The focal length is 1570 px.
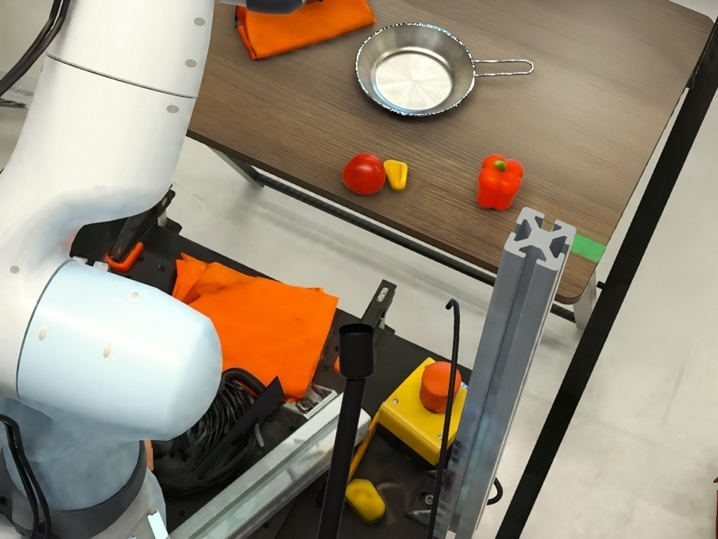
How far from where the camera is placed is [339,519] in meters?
1.134

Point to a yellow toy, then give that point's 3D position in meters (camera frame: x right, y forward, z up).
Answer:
[397, 170], at (0.043, 1.717, 0.109)

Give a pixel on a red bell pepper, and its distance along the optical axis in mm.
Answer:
(494, 192), 1668 mm

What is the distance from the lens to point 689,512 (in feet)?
7.563

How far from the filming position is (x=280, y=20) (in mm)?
1816

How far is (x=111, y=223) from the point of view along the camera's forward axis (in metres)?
1.662

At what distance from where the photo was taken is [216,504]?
1444mm

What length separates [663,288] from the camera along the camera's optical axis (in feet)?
8.248

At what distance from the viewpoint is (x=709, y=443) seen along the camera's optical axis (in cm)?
236.8

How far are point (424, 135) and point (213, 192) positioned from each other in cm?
86.0

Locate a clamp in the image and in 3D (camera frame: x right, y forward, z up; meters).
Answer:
(387, 289), at (0.029, 1.587, -0.020)

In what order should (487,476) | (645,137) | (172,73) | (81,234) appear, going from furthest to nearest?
(645,137), (81,234), (487,476), (172,73)

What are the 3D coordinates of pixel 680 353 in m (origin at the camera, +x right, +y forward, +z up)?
(0.502, 2.451, -0.131)

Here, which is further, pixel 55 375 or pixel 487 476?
pixel 487 476

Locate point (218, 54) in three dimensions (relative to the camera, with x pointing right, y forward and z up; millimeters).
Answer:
(-162, 1803, 247)

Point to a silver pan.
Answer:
(409, 61)

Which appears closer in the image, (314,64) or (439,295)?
(314,64)

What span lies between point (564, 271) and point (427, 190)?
0.575 ft

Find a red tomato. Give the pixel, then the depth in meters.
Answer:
(362,173), 1.682 meters

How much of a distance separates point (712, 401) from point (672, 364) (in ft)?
0.275

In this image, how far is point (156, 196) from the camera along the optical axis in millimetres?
1108

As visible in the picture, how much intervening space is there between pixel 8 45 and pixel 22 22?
5.5 centimetres
